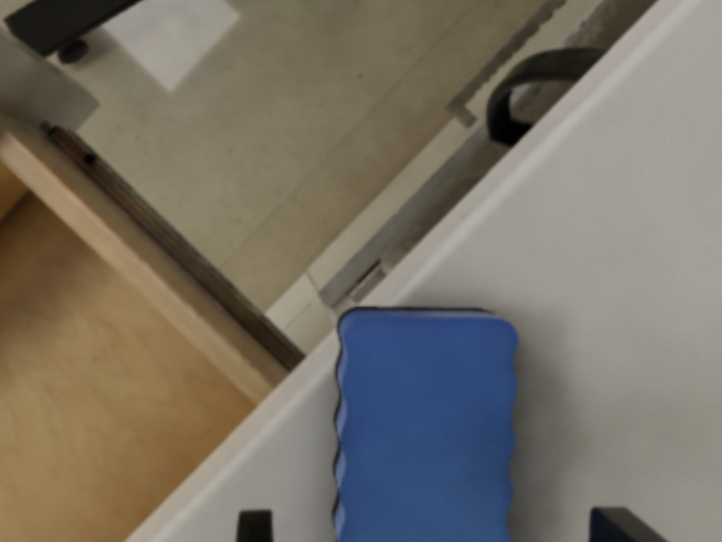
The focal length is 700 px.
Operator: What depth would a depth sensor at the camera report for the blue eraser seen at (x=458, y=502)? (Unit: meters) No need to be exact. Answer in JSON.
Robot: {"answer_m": 0.21}
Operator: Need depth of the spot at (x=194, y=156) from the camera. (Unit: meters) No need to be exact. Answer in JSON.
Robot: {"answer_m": 1.05}
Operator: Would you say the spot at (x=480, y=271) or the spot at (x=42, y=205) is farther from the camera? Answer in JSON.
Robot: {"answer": "spot at (x=42, y=205)"}
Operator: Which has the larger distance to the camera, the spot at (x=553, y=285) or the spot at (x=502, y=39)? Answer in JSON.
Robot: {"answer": "spot at (x=502, y=39)"}
